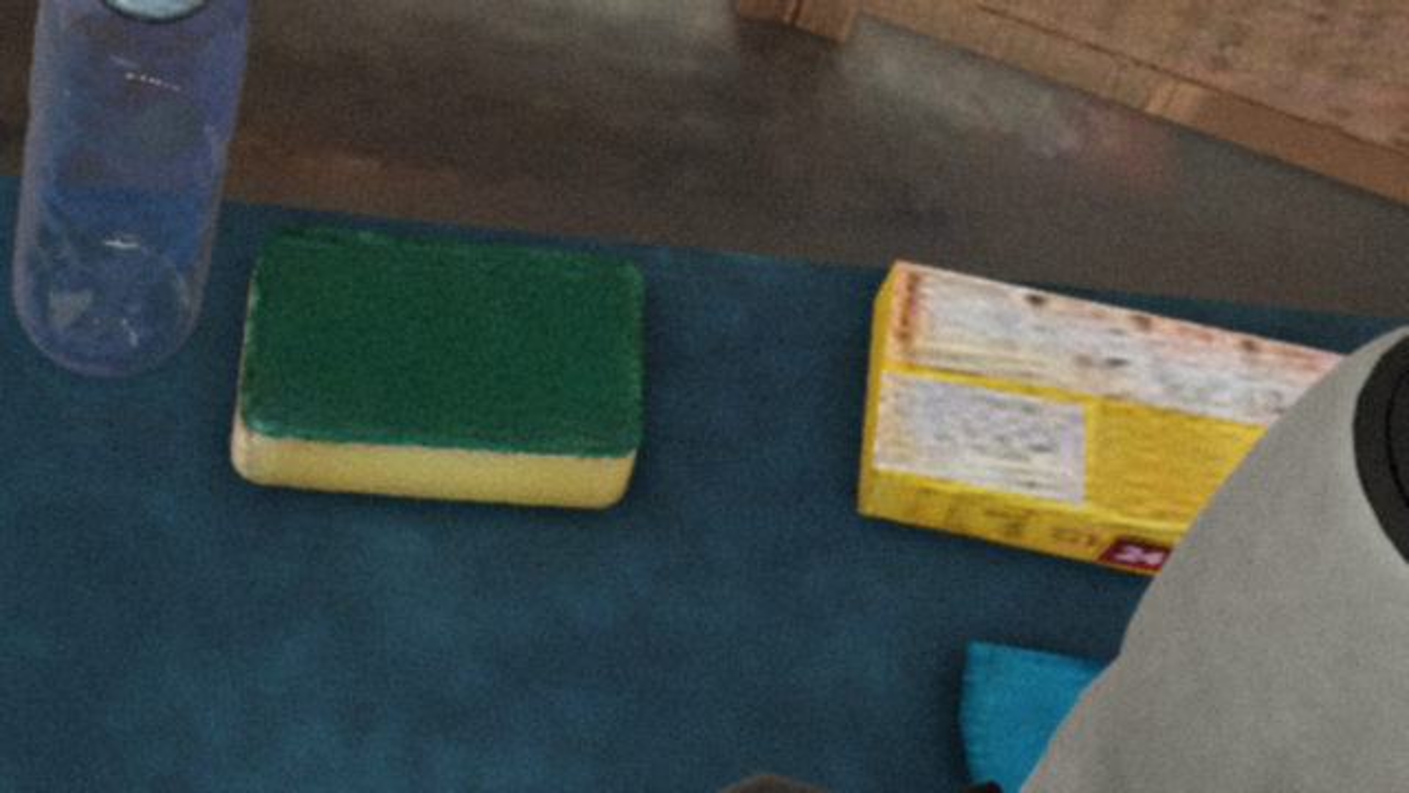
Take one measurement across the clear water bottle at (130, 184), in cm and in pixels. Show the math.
Real size ~ 5.1 cm
Edge pixels: (22, 174), (222, 193)
Apparent size = sqrt((222 - 22)**2 + (193 - 174)**2) = 201 px
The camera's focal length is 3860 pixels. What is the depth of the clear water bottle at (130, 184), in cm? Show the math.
Depth = focal length * real size / apparent size = 3860 * 5.1 / 201 = 97.9 cm
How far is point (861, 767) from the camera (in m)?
1.04
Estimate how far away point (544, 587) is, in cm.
104.8
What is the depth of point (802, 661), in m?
1.05
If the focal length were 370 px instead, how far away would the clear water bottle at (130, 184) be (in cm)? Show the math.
Depth = focal length * real size / apparent size = 370 * 5.1 / 201 = 9.4 cm
